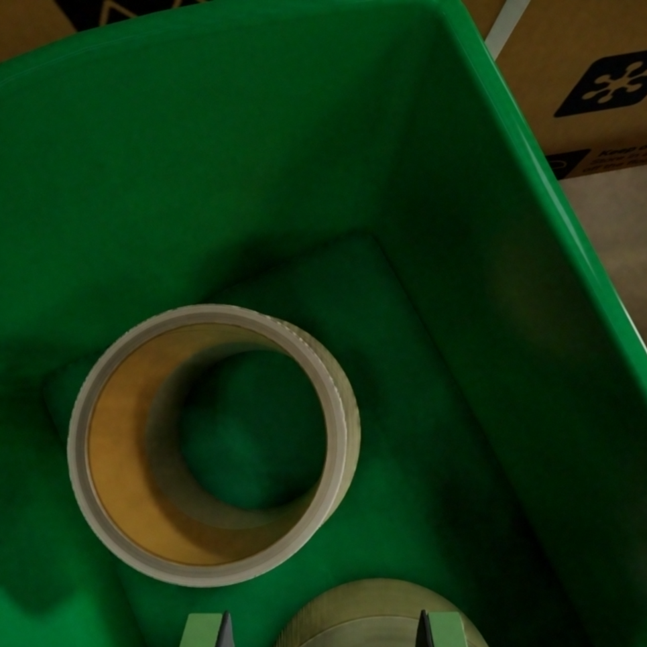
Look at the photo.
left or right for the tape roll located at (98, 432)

It's left for the tape roll located at (98, 432).

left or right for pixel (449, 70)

It's right for pixel (449, 70).

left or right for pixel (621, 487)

It's right for pixel (621, 487).

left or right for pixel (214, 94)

It's left for pixel (214, 94).

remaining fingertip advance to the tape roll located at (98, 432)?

Approx. 6.3 centimeters.

